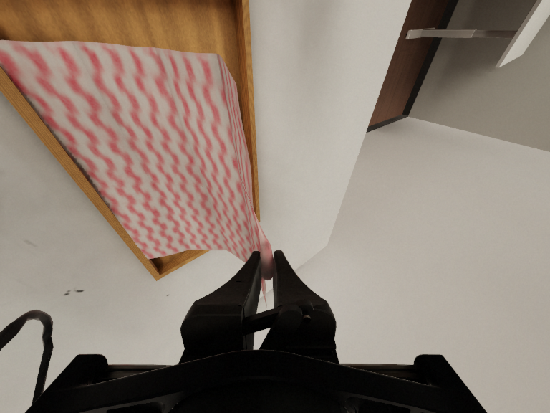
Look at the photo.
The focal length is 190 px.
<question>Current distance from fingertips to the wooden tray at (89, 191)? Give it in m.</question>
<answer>about 0.185 m</answer>
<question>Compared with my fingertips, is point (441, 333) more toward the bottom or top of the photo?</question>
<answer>bottom</answer>
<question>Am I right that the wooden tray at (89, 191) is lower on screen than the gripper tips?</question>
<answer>no</answer>
